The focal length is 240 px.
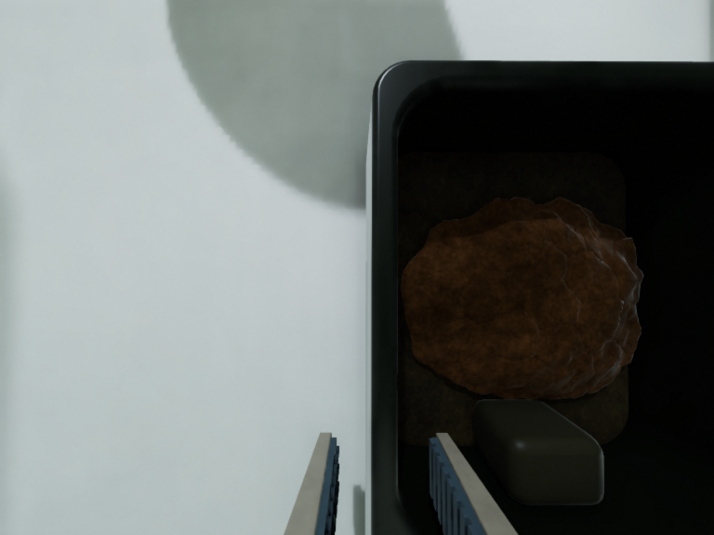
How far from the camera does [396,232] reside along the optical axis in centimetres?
8.1

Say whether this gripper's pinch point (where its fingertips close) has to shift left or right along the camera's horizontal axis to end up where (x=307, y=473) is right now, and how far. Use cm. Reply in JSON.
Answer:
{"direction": "left", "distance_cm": 2.4}

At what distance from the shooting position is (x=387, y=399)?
79mm

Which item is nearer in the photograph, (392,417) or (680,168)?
(392,417)

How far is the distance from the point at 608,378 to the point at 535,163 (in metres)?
0.118

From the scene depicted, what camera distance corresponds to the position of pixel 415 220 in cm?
12.8

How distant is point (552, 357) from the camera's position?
10.8 centimetres

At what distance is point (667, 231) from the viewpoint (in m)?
0.110

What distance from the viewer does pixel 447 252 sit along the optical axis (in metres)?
0.120

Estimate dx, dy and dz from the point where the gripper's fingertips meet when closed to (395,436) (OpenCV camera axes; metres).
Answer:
(0.003, -0.013, -0.004)

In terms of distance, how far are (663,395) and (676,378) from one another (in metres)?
0.011

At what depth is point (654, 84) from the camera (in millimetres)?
82

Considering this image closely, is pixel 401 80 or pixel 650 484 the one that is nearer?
pixel 401 80

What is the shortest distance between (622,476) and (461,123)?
6.92 inches

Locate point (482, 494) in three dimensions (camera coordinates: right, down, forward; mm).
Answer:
(33, 59, 61)

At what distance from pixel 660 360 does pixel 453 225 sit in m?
0.118

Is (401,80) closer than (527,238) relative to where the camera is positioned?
Yes

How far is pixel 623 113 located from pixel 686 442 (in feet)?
0.478

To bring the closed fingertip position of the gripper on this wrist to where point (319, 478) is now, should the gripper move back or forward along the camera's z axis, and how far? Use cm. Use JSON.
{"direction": "back", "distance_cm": 1.8}

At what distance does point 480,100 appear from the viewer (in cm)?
9.0

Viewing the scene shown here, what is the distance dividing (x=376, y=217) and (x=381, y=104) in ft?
0.128

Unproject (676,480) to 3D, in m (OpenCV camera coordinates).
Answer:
(0.138, 0.092, 0.101)

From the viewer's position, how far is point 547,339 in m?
0.109

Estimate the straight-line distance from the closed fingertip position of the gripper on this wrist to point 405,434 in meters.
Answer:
0.049

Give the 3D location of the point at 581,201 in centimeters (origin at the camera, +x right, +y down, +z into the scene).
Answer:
(12.2, -3.6, 12.8)
